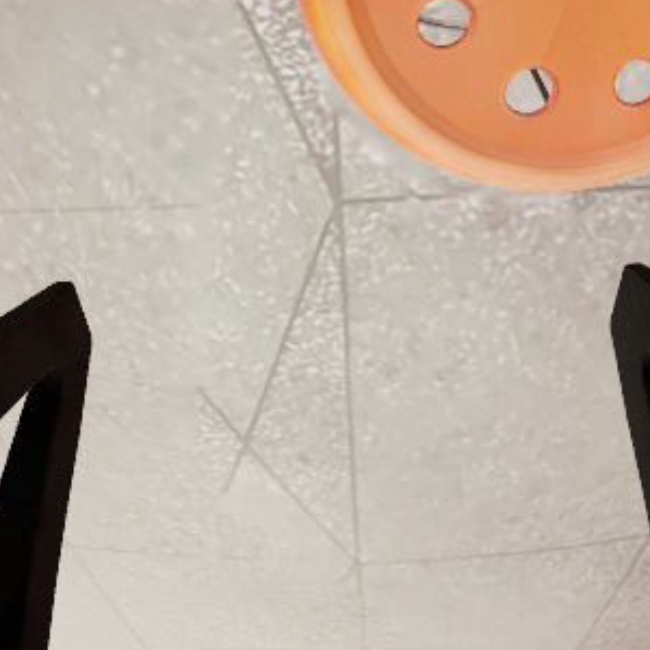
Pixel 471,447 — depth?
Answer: 112.7 cm
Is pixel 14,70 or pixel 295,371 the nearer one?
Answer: Pixel 14,70
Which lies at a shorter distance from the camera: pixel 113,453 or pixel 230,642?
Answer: Pixel 113,453
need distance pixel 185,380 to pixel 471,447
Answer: 45.8 cm
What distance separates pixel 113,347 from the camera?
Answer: 98.1 cm
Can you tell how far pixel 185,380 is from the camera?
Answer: 102.3 cm
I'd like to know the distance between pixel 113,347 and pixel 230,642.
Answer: 116.7 cm
